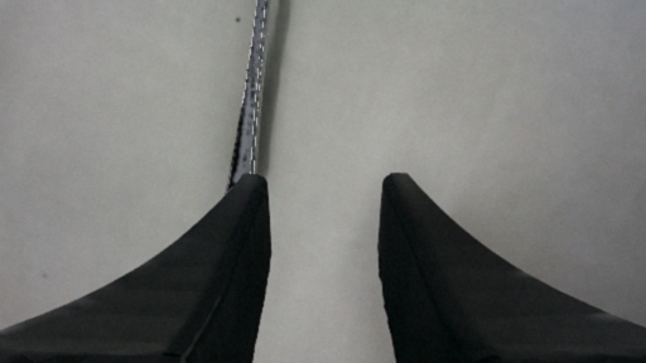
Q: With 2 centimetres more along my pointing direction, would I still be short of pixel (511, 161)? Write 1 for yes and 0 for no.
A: 1
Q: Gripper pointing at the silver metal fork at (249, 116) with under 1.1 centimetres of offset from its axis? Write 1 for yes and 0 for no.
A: 0
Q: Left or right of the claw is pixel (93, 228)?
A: left
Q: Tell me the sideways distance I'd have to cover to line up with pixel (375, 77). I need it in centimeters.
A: 1.7 right
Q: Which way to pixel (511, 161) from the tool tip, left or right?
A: right
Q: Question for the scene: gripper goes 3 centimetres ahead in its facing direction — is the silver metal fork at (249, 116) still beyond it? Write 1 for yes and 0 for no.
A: 1
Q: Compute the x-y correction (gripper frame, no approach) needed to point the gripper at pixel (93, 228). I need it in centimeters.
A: 9.3 left, 5.6 down
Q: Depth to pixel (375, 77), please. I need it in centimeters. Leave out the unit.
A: 17.3
